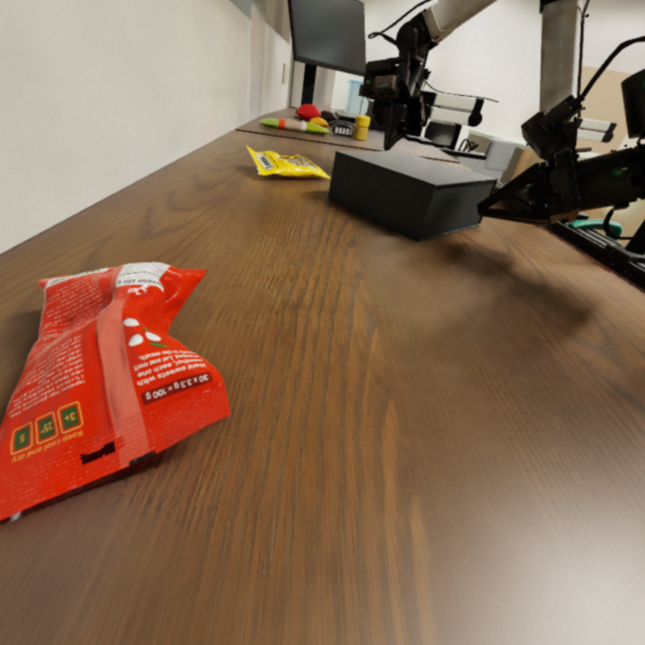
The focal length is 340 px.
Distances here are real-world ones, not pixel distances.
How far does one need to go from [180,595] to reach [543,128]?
0.508 m

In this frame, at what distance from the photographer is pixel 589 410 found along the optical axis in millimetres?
260

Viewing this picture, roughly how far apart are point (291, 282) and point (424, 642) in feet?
0.851

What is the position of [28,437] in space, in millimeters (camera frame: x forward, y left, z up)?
(162, 138, -51)

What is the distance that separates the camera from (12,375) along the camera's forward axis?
20.4 centimetres

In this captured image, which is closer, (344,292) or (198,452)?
(198,452)

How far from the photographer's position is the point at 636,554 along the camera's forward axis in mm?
186

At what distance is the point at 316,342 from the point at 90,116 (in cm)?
52.2

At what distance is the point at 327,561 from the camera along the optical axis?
161 millimetres

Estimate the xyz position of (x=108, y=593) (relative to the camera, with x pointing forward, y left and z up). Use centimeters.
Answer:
(14.1, 8.2, -9.9)

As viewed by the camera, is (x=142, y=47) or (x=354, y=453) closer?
(x=354, y=453)

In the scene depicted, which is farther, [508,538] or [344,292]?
[344,292]

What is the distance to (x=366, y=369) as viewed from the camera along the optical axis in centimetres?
25.6

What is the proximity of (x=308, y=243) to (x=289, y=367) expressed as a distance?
0.218 m

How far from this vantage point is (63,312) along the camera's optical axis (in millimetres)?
204

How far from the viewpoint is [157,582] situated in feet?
0.478

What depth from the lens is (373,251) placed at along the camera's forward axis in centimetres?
42.8
